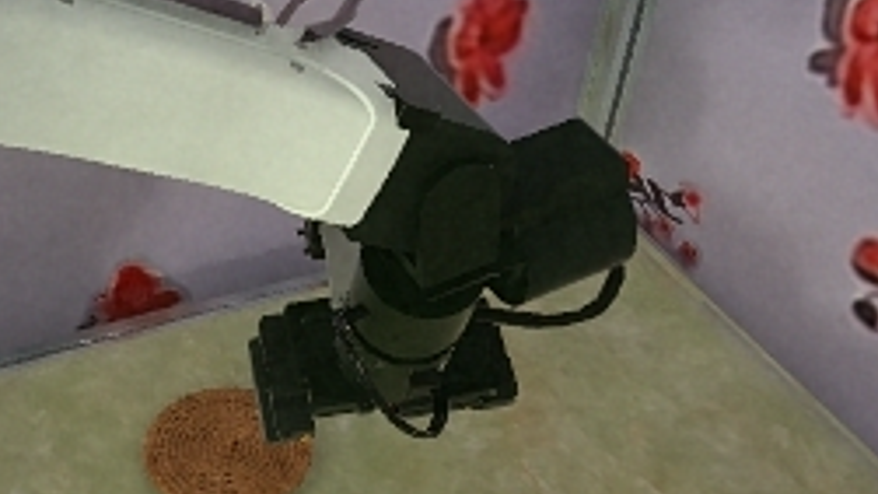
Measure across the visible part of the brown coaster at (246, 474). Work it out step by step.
True size ~ 10.6 cm
Edge pixels: (143, 450), (310, 450)
Apparent size = 310 - 143 = 167 px
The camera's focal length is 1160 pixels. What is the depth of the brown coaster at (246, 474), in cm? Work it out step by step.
Distance = focal length * true size / apparent size = 1160 * 10.6 / 167 = 73.6 cm
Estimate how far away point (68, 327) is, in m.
0.890
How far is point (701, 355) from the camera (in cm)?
84.1
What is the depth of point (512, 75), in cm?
91.4
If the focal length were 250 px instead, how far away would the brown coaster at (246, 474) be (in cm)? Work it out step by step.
Distance = focal length * true size / apparent size = 250 * 10.6 / 167 = 15.9 cm
